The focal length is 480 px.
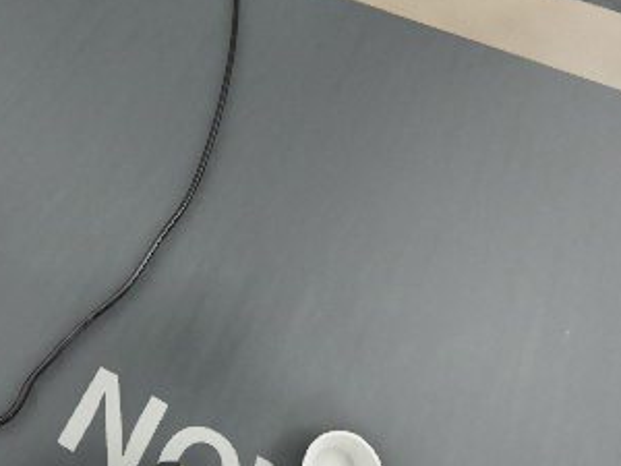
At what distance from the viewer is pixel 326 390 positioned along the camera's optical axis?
264mm

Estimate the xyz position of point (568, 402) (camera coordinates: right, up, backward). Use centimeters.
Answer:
(12.9, -8.5, -28.2)

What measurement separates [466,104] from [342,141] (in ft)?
0.307

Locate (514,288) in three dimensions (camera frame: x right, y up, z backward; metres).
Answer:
(0.112, -0.029, -0.300)

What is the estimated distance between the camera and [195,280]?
27.2cm

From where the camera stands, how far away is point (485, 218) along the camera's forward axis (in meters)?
0.313

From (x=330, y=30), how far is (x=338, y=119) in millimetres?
79

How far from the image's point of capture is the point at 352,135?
320 millimetres

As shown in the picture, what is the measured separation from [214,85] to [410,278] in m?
0.180

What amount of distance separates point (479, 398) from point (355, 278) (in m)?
0.086

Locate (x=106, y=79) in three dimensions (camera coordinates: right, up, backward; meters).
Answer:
(-0.145, 0.109, -0.308)

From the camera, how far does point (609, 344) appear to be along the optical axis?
29.7cm

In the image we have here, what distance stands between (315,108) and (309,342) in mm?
154

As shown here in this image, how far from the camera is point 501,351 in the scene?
11.26 inches

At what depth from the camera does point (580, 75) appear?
366mm

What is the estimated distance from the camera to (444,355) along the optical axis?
28.0 cm

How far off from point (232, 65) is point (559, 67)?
23.7 centimetres

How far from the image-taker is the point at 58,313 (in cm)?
25.3
